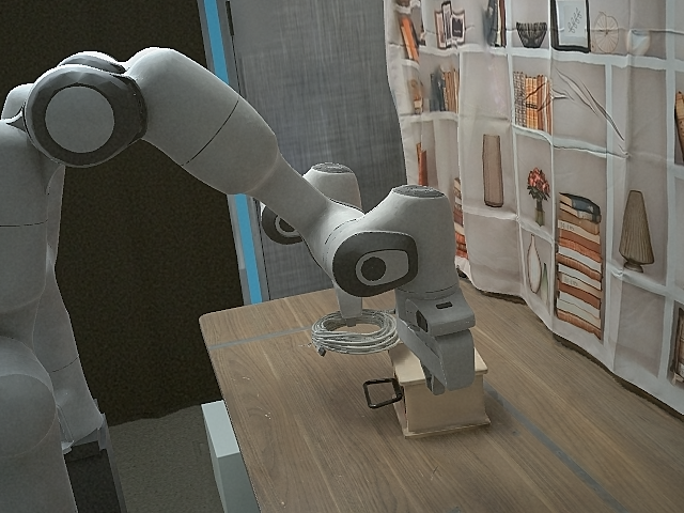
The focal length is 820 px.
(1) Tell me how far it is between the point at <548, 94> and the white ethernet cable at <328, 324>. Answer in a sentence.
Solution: The actual distance between the point at <548, 94> and the white ethernet cable at <328, 324> is close to 0.60 metres.
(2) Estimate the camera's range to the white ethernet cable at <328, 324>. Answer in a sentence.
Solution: Looking through the camera, the white ethernet cable at <328, 324> is about 1.50 metres away.
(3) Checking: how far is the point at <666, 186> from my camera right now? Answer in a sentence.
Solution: Seen from the camera, the point at <666, 186> lies at a depth of 1.28 metres.
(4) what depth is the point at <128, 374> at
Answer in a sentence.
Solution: Along the camera's viewing axis, the point at <128, 374> is 3.29 metres out.
